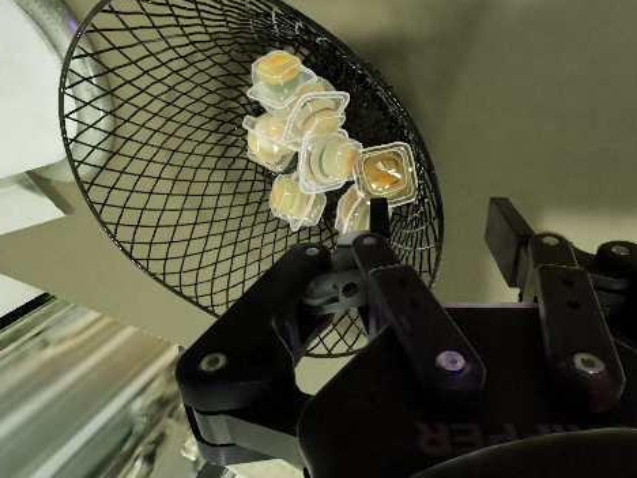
> Does the packaged food at <327, 160> appear closer to the camera than the black basket at <418, 140> in this picture? Yes or no?
No
> Figure out whether pixel <176, 391> or pixel <165, 183> is nearer the camera.
pixel <165, 183>
> Determine the distance from the packaged food at <327, 160> to pixel <453, 6>. Use mm.
109
> Give the depth of pixel <453, 6> relative to the camera. Use mm.
197
> How much further from the camera does pixel <467, 37> appear to be than pixel <423, 360>, in mm?
129
> Pixel <237, 279> farther than pixel <493, 139> by, in mm?
153
> how far is it pixel <176, 391> to pixel <237, 279>
Use mm.
709
